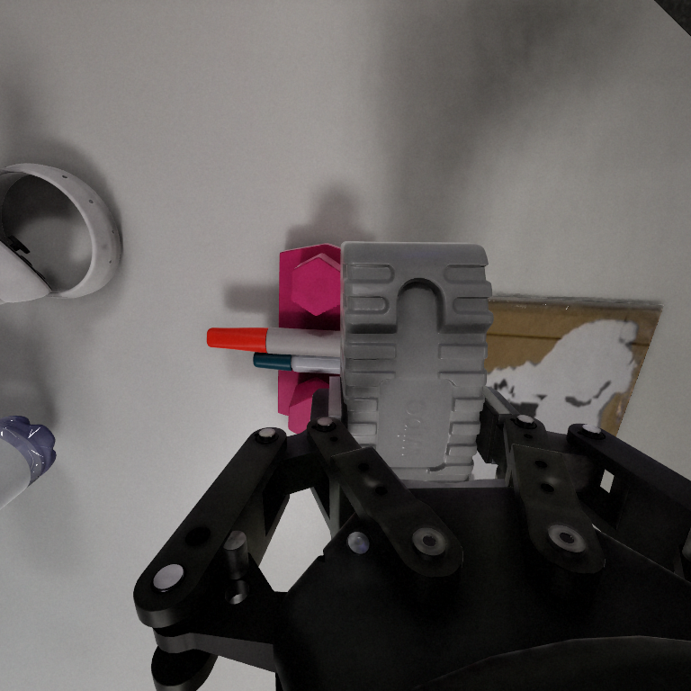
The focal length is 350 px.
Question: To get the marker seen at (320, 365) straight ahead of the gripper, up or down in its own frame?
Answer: Down.

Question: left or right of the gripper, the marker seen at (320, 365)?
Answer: Left.

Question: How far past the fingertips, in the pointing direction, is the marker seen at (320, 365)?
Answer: 3.4 inches.

